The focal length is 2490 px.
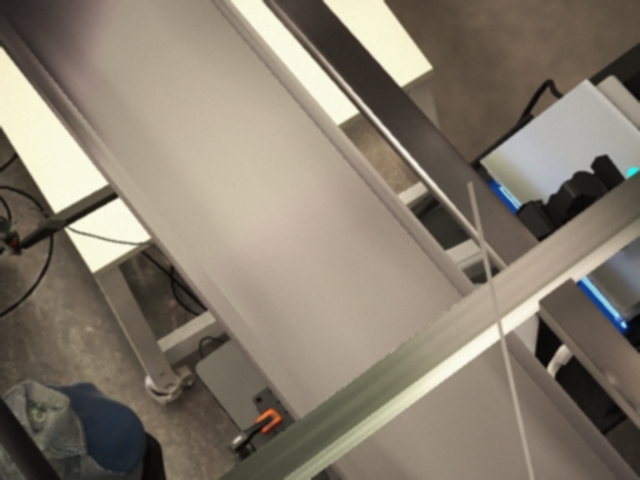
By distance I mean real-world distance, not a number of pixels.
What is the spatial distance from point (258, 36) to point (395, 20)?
221.0 centimetres

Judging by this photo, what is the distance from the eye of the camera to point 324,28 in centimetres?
260.0

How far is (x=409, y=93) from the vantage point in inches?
191.39

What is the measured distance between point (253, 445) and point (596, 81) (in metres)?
0.95

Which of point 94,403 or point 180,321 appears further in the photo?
point 180,321

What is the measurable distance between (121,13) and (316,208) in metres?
0.33

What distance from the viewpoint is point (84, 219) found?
186.84 inches

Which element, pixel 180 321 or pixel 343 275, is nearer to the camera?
pixel 343 275

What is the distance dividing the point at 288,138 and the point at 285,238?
115 mm

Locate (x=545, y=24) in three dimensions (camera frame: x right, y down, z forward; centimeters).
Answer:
(51.0, -48.7, 562.9)

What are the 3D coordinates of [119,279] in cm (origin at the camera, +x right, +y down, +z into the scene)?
(-38.8, 7.6, 481.8)

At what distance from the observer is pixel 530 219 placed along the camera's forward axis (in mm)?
4215

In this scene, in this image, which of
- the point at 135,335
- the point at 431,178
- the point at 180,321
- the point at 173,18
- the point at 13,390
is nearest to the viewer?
the point at 431,178

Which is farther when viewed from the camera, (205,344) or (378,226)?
(205,344)

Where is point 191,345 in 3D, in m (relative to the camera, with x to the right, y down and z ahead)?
(-0.269, 0.222, 5.240)

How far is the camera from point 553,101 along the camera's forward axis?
5.54m

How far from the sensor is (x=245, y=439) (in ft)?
14.60

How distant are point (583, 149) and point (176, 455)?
50.77 inches

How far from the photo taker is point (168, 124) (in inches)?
102.88

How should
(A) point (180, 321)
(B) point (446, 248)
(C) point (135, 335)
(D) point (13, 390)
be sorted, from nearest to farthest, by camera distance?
(D) point (13, 390) → (B) point (446, 248) → (C) point (135, 335) → (A) point (180, 321)

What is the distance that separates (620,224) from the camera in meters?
2.43

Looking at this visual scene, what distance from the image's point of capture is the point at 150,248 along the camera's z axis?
18.155ft

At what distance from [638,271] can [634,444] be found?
879 millimetres
